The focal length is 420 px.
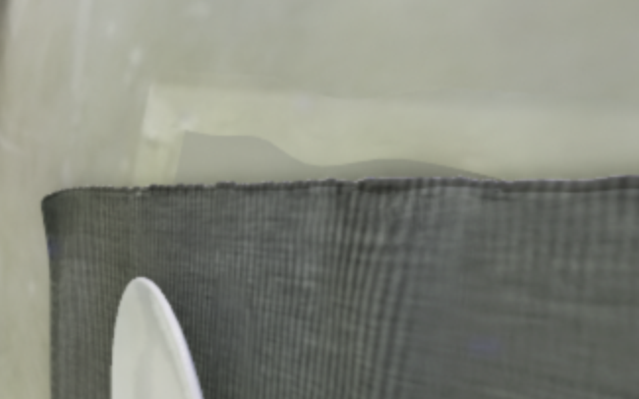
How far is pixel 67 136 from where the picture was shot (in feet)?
0.751

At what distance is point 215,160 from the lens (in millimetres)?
174

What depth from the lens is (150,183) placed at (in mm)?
191

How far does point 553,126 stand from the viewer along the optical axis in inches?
4.92

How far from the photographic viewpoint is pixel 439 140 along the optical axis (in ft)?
0.446

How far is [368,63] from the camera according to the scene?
148 millimetres

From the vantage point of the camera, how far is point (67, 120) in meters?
0.230

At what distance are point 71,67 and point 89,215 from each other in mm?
89

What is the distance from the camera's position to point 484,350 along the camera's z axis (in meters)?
0.121

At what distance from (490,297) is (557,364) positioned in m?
0.020

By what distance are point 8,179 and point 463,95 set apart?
29.1 cm

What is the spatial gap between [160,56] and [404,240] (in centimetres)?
13.9

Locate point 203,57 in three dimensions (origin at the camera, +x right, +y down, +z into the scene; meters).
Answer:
(-0.051, -0.058, 0.181)

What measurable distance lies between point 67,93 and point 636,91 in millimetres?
244

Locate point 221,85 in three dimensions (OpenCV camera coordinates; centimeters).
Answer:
(-4.2, -4.4, 17.5)

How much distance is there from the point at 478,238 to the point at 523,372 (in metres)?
0.035

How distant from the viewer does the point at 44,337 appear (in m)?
0.231

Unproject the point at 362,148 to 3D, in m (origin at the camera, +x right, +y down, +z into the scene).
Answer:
(0.010, -0.014, 0.146)
